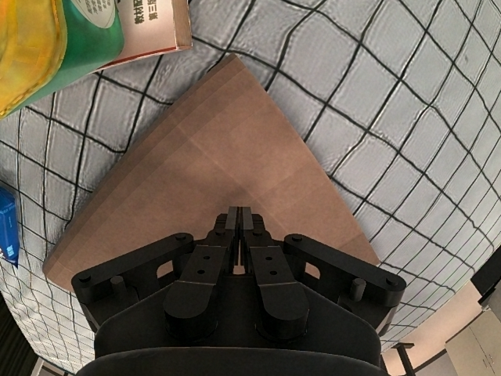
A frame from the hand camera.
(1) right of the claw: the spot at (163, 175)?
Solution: No.
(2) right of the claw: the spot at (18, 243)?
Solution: No.
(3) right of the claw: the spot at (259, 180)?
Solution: Yes.
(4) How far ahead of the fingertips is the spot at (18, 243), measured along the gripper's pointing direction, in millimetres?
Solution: Around 34 mm.
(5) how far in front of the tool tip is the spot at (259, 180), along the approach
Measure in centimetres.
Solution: Around 2.1 cm.
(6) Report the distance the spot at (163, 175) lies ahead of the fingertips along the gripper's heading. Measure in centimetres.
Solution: Around 0.8 cm.
